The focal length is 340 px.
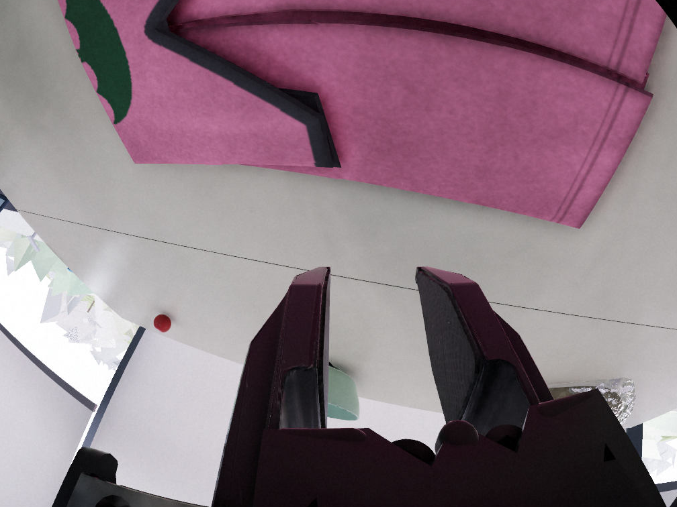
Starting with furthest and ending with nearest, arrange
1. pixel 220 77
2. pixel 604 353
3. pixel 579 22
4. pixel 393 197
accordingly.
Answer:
1. pixel 604 353
2. pixel 393 197
3. pixel 220 77
4. pixel 579 22

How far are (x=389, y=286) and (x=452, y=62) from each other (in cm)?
18.0

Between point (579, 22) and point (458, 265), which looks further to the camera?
point (458, 265)

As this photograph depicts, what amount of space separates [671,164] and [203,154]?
0.25 metres

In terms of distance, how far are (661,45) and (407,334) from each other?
30.2cm

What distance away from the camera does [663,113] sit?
3.59 inches

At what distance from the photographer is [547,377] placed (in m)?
0.32

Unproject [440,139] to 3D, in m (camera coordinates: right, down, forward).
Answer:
(0.045, -0.050, 0.138)

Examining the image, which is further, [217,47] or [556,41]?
[217,47]

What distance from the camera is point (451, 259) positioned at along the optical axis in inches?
8.41

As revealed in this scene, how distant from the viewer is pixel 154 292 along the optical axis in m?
0.46

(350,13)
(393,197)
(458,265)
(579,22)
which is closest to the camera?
(579,22)

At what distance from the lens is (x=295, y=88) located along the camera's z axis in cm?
13.7

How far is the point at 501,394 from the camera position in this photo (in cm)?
5.6

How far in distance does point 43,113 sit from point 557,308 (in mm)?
460

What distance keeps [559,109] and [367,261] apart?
16.3 cm

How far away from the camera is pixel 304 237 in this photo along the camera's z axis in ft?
0.79

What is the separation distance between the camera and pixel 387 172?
16.2cm

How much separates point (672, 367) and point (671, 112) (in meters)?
0.34

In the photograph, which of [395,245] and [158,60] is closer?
[158,60]

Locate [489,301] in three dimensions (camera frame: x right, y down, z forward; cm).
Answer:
(11.5, 3.7, 23.9)

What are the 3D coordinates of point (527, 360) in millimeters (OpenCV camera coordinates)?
(39, 22, 61)

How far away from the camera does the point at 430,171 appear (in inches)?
6.06
